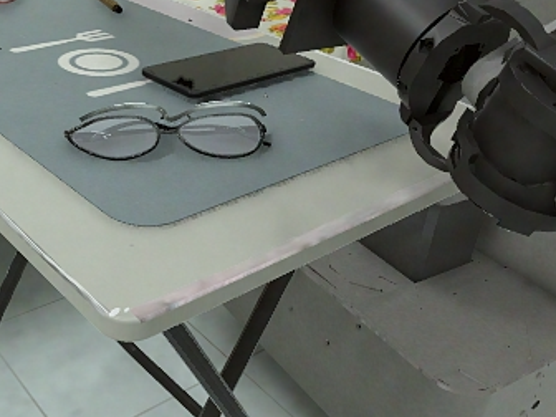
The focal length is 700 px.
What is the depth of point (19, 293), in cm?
127.7
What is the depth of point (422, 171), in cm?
49.1
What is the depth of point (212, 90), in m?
0.572
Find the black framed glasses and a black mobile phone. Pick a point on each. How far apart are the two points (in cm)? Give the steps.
Black framed glasses: pixel (124, 131), depth ≈ 47.8 cm
Black mobile phone: pixel (224, 65), depth ≈ 62.6 cm
Gap across the image ≈ 10.3 cm
Depth gap = 62.6 - 47.8 = 14.8 cm
Total distance = √(gap across the image² + depth gap²) = √(10.3² + 14.8²) = 18.0 cm
